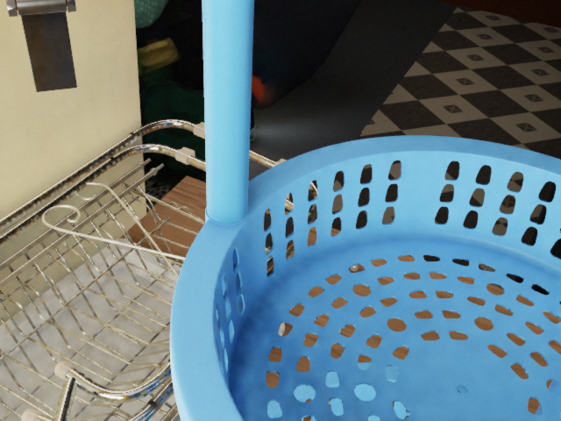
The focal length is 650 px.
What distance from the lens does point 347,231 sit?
41.5 centimetres

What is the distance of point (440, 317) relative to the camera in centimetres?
37.6

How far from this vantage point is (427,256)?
6.162ft

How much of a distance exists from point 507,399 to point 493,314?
0.058m

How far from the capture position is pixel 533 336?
1.210ft

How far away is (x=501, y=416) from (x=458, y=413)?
0.071 ft

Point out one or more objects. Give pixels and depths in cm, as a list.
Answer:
- blue support rod (233, 86): 28.5 cm
- metal wire dish rack (24, 267): 61.4 cm

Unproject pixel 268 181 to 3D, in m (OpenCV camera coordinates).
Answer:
(-0.007, -0.016, 0.364)

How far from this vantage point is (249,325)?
14.28 inches

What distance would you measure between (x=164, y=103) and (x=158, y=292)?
1.363 m

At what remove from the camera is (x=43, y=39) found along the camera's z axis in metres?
0.366

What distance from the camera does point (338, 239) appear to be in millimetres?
415

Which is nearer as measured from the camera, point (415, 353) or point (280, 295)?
point (415, 353)

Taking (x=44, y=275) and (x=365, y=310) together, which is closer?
(x=44, y=275)

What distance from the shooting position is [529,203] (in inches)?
15.82

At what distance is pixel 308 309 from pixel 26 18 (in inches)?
8.79

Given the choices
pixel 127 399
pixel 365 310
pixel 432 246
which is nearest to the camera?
pixel 432 246

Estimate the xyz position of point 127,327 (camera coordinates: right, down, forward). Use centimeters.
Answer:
(-16.3, 12.4, 69.6)
